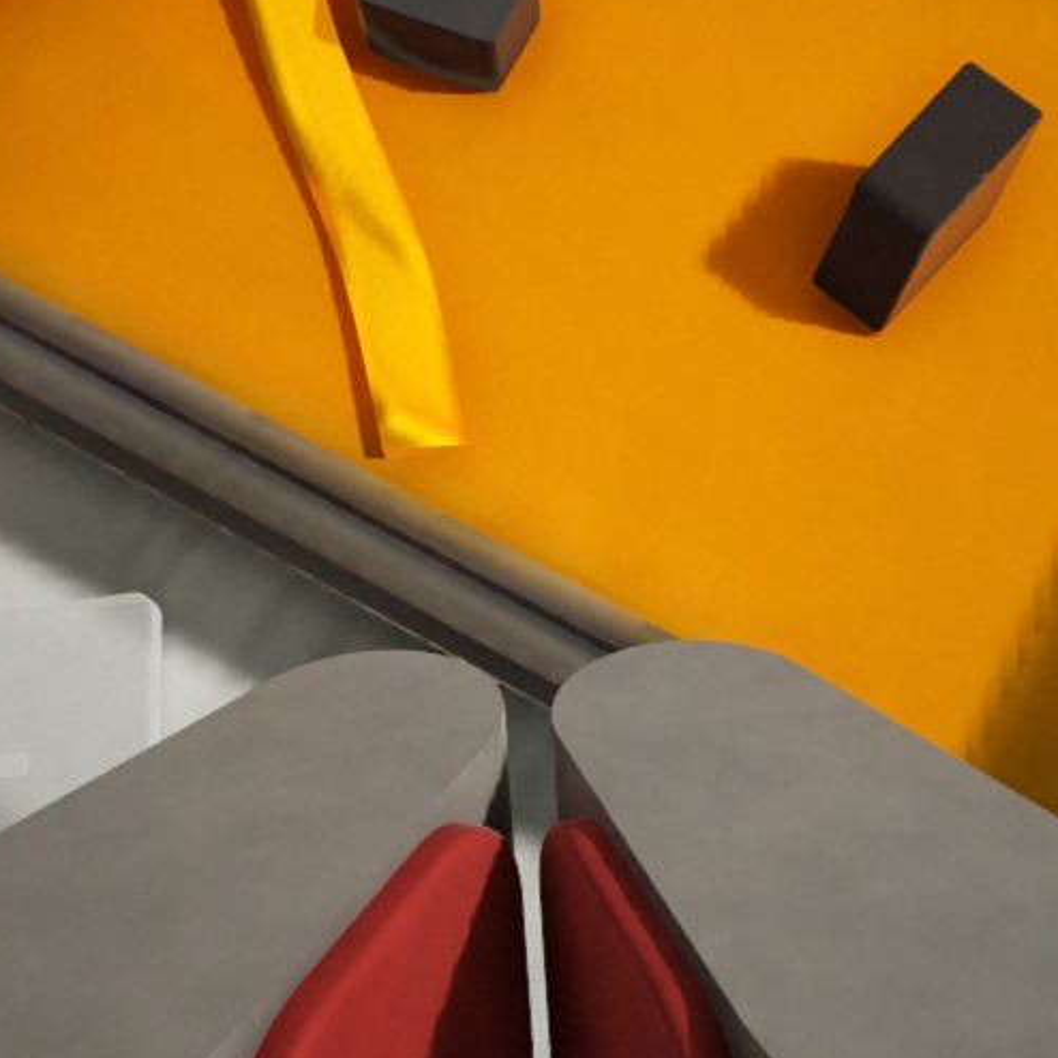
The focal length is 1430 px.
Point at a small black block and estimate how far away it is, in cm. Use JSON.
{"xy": [936, 204], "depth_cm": 14.7}
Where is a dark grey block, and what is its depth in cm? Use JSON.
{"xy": [440, 5], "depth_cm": 16.6}
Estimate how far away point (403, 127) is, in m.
0.172
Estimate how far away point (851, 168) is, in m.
0.171
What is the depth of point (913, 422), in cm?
15.8
